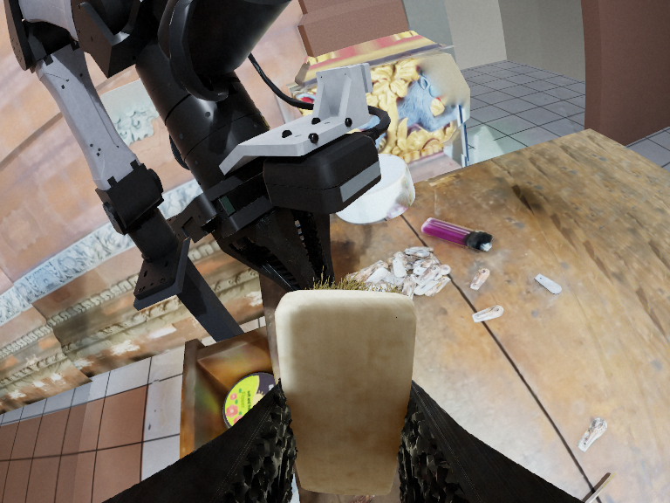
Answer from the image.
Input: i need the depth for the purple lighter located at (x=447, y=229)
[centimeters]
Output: 34.5 cm
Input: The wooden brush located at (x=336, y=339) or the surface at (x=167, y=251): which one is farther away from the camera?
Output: The surface at (x=167, y=251)
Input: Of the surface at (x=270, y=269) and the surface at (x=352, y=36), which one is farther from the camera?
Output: The surface at (x=352, y=36)
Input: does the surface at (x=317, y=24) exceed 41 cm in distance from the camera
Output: Yep
